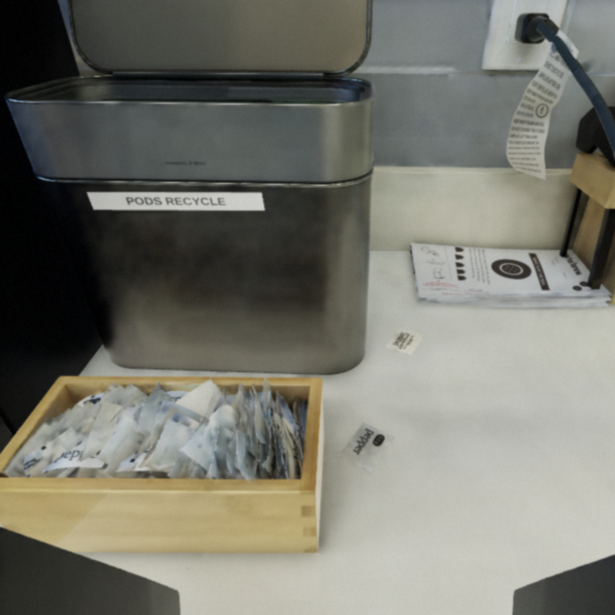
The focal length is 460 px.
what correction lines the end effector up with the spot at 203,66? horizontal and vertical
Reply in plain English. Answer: Move 4.4 inches left and 9.5 inches up to align with the spot at 203,66.
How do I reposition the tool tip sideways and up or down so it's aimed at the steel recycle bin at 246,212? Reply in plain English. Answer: It needs 2.6 inches left and 4.6 inches up.
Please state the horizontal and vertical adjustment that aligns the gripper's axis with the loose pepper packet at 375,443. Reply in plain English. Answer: The sideways and vertical offset from the gripper's axis to the loose pepper packet at 375,443 is 0.9 inches right and 1.9 inches down.
